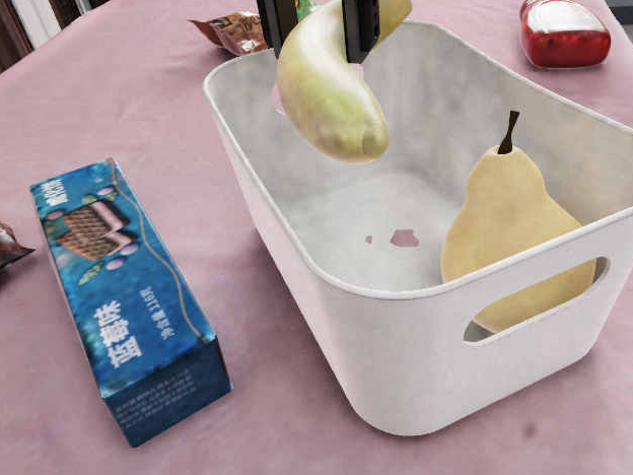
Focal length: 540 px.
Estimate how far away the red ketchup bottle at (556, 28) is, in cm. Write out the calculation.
Actual size: about 8.2 cm
Edges: (520, 28), (606, 28)
Size in pixels = 606 - 520 = 86 px
Distance from the camera = focal length * actual size / size in pixels = 540 * 8.2 / 86 = 51.5 cm
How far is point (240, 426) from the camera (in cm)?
27.1
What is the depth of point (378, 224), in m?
0.379
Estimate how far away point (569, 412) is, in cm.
26.0
